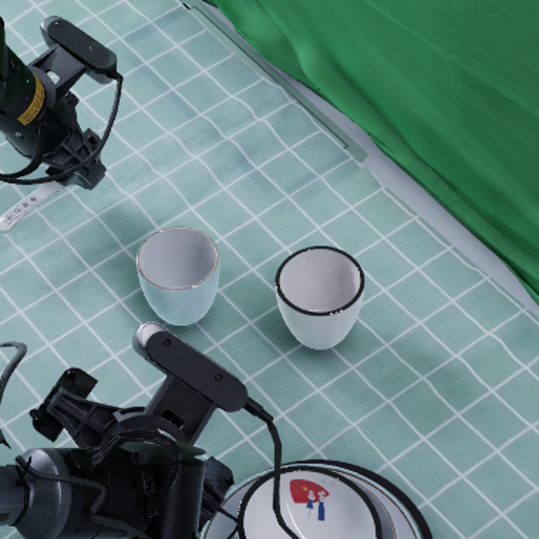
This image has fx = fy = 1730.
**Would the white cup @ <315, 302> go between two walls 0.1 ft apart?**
No.

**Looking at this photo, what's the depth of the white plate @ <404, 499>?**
Looks like 4.6 ft.

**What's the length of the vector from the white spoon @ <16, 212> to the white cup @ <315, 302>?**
Just about 0.9 ft.

